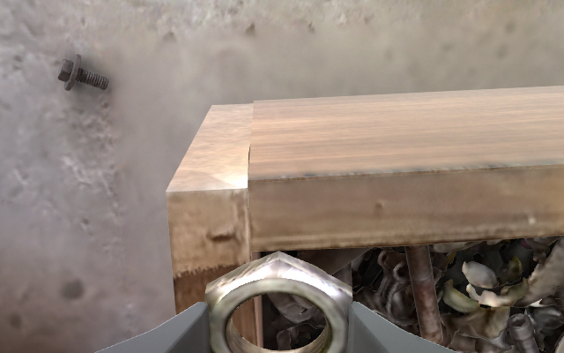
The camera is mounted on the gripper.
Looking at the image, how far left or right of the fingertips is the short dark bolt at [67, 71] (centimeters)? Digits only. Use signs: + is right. -11.6
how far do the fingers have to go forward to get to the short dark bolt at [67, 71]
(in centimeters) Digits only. 22.1
